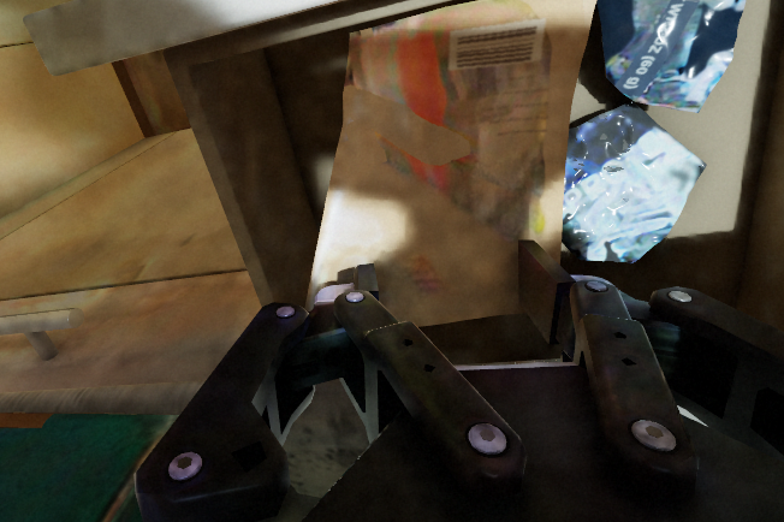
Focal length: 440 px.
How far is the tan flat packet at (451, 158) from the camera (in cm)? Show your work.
Real span ≈ 10.8 cm
Edges: (426, 325), (476, 1)
Span in pixels = sqrt((476 - 426)^2 + (325 - 1)^2) = 328 px
Depth = focal length * real span / span in pixels = 440 * 10.8 / 328 = 14.5 cm
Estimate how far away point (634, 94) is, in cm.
18.4
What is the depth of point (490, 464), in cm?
6.5
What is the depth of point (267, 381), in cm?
9.5
